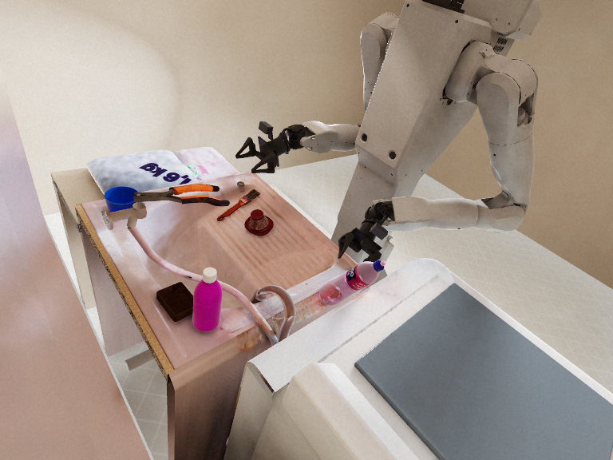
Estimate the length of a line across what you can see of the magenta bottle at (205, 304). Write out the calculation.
Physical span: about 6.1 cm
Edge pixels: (193, 304), (220, 306)
Apparent span = sqrt((220 - 193)^2 + (306 - 304)^2) = 27 px
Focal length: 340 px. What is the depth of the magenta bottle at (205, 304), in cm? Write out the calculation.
Distance = focal length * physical span / apparent span = 340 * 6.1 / 27 = 76.8 cm
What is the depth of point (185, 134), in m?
2.41
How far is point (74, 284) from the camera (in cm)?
178.4
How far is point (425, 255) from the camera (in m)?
2.76
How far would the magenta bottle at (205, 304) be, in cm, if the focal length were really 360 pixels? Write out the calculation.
Distance = focal length * physical span / apparent span = 360 * 6.1 / 27 = 81.3 cm
